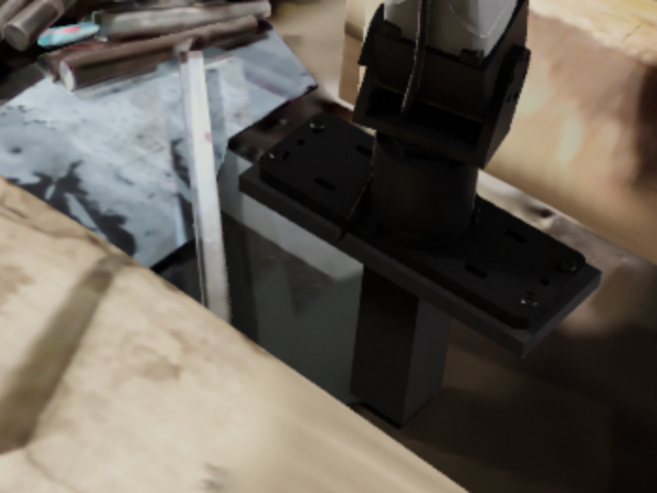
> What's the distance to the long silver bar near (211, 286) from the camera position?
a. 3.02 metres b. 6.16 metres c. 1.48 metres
c.
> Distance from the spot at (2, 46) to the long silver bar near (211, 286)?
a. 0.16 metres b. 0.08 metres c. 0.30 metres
c.
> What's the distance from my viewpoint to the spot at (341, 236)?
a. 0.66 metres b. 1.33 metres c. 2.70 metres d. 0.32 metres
b.
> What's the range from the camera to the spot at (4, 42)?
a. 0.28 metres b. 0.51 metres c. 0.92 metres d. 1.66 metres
d.
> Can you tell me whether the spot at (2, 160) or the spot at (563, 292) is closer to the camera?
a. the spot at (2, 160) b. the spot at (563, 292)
b.
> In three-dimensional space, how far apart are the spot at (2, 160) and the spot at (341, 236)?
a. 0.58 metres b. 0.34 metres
b.
